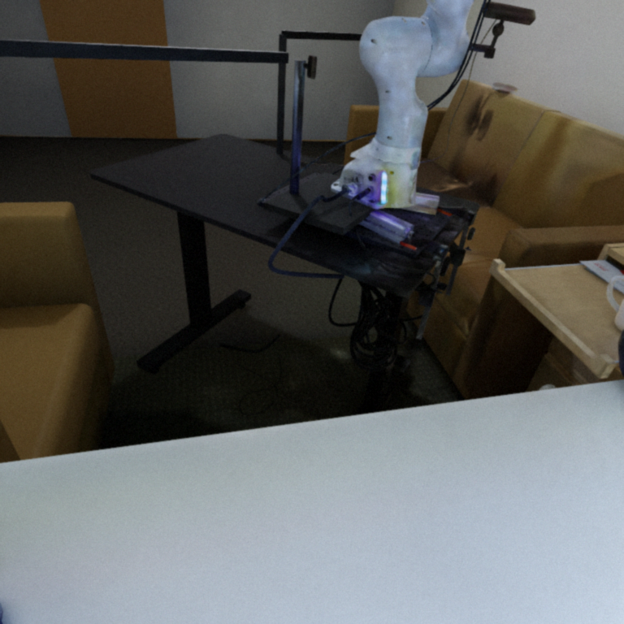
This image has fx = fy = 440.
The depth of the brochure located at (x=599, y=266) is 1.13 meters.
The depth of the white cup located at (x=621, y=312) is 0.91 meters.
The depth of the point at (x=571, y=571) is 0.44 meters.
